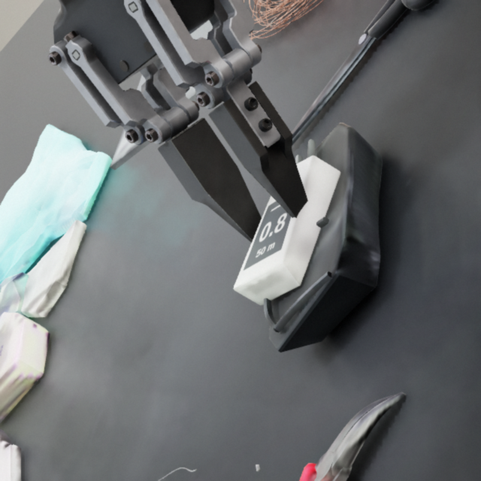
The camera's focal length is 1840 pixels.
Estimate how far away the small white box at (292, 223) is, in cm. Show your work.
Actual size ≈ 6.4 cm
Edge pixels: (259, 305), (319, 158)
Size in pixels = sqrt((319 - 259)^2 + (305 - 158)^2) = 159 px
Depth = focal length * actual size / size in pixels = 1840 * 6.4 / 159 = 74.1 cm
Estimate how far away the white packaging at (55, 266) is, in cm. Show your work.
Actual size ≈ 6.8 cm
Edge pixels: (24, 314), (84, 223)
Size in pixels = sqrt((84 - 24)^2 + (314 - 223)^2) = 109 px
Depth = focal length * actual size / size in pixels = 1840 * 6.8 / 109 = 114.8 cm
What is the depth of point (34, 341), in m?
1.070
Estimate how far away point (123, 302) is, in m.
0.996
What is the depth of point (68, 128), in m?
1.333
